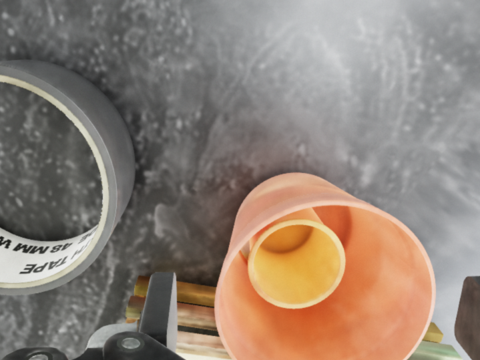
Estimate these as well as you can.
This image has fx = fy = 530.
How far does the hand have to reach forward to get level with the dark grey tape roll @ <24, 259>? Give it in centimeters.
6.1
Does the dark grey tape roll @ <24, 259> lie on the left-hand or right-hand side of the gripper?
left
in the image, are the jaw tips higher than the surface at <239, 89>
no
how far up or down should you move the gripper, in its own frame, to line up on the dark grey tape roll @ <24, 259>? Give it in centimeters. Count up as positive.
-1.7
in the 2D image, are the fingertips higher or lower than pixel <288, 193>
lower
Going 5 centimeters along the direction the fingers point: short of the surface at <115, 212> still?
no
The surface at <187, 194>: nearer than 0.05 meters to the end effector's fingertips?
no
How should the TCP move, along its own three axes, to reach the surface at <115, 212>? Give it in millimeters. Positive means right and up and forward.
-69, 13, 37
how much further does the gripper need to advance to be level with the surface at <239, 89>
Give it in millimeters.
87
